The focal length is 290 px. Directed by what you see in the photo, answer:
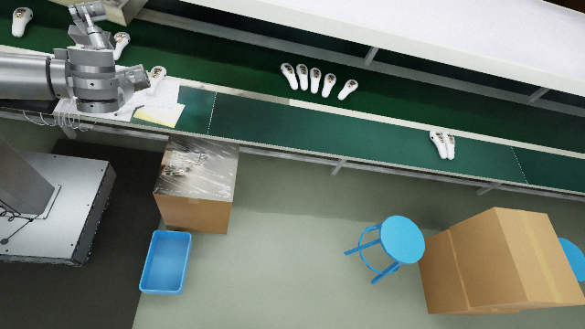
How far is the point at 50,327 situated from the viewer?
1516 mm

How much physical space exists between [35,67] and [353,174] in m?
2.131

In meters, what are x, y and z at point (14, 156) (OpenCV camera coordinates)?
(-1.103, -0.031, 1.149)

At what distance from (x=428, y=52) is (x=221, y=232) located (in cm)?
161.5

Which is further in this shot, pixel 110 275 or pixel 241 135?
pixel 110 275

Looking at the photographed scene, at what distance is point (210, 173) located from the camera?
1537 mm

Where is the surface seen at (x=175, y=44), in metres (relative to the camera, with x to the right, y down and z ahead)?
(-0.697, -0.714, 1.722)

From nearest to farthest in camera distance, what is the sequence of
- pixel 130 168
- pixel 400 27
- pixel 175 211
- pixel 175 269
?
pixel 400 27 < pixel 175 211 < pixel 175 269 < pixel 130 168

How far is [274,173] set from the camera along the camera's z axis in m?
2.305

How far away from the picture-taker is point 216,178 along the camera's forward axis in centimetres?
152.7

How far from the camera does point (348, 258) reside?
210.3 cm

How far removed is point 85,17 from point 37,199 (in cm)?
83.6

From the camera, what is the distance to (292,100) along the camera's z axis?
1.724m

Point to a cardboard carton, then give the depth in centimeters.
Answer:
(183, 214), 165.4 centimeters

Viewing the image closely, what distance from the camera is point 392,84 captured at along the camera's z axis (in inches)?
80.12

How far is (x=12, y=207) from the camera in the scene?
4.268 feet

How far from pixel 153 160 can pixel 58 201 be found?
720mm

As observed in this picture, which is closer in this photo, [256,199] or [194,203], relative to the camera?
[194,203]
